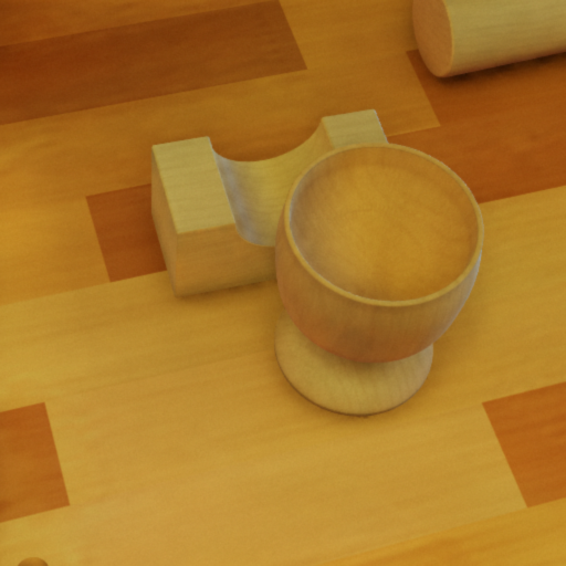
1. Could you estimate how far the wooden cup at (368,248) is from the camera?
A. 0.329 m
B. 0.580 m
A
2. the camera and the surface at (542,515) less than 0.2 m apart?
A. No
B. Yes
A
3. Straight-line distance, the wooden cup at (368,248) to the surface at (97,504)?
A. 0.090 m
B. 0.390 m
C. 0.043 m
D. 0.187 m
A
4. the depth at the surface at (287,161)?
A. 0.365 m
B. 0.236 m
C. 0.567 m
A
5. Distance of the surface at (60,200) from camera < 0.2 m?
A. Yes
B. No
B
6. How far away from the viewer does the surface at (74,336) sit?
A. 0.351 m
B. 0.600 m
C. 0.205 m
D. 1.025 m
A
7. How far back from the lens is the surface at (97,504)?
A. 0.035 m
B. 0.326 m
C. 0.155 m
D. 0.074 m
B
